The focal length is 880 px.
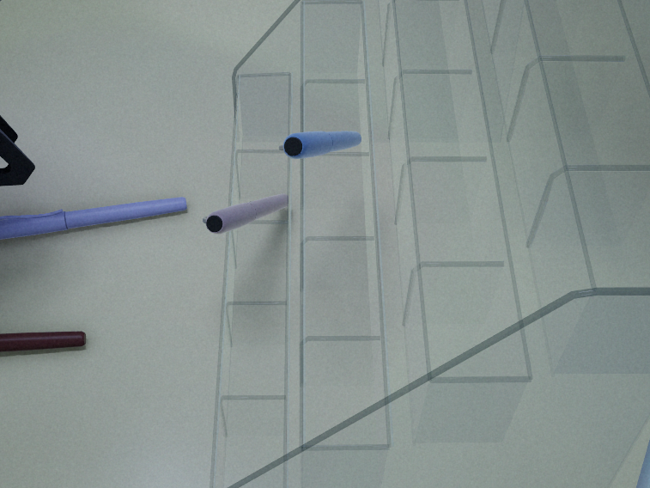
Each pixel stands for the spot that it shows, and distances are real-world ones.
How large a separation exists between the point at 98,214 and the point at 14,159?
0.115 metres

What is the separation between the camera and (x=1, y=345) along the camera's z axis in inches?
22.05

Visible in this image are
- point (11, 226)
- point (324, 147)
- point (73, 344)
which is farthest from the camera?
point (11, 226)

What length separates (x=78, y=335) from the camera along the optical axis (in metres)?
0.565

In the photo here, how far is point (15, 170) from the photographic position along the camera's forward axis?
519 millimetres

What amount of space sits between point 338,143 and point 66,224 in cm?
22.2

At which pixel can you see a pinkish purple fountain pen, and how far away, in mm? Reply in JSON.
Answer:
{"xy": [240, 218], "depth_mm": 519}

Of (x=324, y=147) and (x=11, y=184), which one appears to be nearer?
(x=324, y=147)

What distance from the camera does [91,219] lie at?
0.622 m

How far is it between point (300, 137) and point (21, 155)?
17.9 centimetres

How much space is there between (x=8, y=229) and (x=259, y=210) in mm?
188

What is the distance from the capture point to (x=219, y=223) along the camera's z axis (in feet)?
1.624

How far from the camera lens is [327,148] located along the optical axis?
48.8cm

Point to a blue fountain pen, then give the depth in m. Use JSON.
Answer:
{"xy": [294, 147], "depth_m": 0.446}

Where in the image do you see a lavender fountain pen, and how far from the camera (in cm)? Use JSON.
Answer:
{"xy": [67, 219], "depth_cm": 61.9}

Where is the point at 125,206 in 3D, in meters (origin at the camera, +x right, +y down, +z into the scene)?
(-0.142, -0.027, 0.627)

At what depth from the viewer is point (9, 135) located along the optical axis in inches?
21.59

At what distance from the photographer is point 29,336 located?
1.846ft

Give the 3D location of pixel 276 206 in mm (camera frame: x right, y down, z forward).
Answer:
(-33, -25, 592)

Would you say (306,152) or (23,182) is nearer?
(306,152)

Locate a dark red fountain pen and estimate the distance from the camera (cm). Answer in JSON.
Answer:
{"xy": [69, 338], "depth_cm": 56.4}
